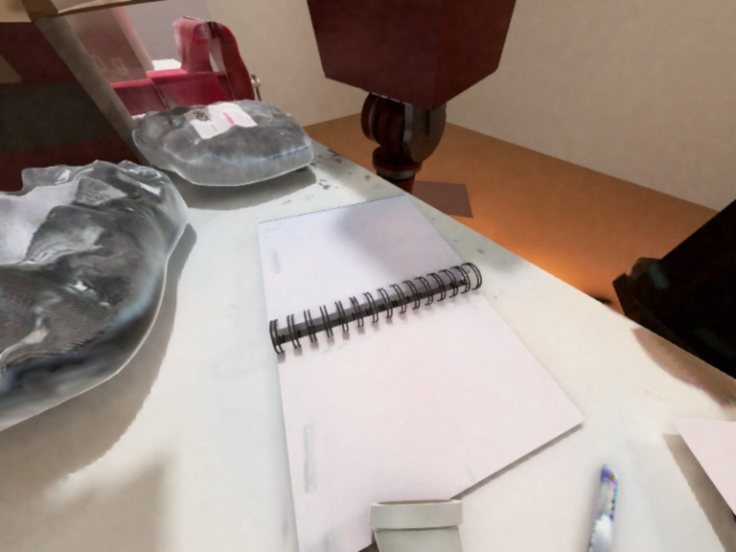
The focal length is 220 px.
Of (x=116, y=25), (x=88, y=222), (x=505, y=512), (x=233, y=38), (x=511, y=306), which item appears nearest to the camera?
(x=505, y=512)

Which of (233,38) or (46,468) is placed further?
(233,38)

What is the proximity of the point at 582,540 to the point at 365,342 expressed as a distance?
6.36 inches

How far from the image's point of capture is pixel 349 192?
0.343 meters

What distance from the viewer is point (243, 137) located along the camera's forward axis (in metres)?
0.295

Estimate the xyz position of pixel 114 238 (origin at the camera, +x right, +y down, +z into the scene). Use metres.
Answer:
(-0.187, -0.028, 0.165)

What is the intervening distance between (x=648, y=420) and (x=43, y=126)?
641 mm

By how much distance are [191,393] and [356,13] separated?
50.8 centimetres

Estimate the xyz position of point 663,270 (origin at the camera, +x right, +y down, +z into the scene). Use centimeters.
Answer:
(82.9, -1.5, 62.9)

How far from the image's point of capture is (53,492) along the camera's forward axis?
5.17 inches

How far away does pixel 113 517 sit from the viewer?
0.125 m

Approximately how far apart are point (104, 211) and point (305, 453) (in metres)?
0.240

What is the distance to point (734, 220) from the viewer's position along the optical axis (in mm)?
493

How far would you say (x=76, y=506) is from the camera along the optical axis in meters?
0.128

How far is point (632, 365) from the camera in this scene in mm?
183

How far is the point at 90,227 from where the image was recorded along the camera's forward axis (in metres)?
0.159

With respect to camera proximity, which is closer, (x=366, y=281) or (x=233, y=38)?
(x=366, y=281)
